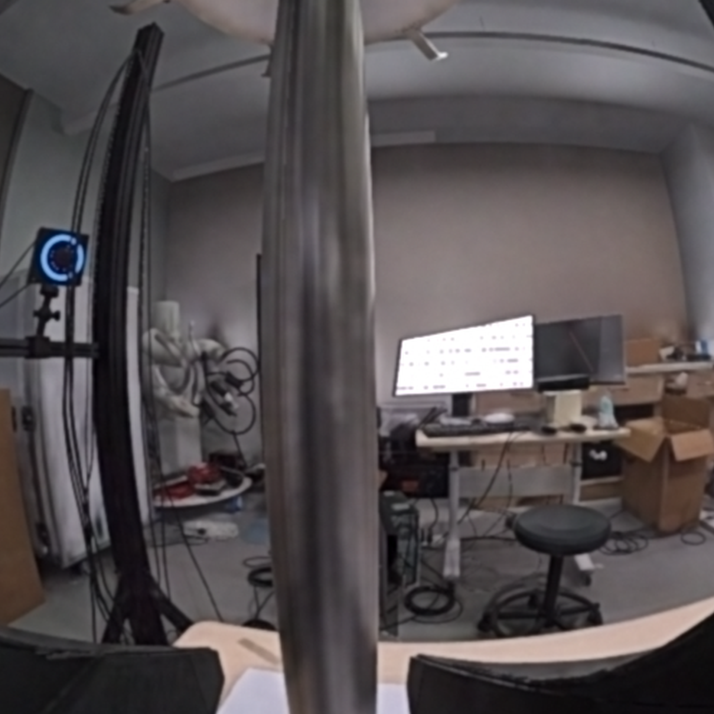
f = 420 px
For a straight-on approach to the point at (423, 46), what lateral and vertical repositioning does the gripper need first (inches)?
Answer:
1.3 inches to the right / 6.5 inches up
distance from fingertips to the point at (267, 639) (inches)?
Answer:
approx. 15.9 inches
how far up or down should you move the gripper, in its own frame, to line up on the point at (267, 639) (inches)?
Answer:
10.7 inches down
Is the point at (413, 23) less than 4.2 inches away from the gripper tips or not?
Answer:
nope
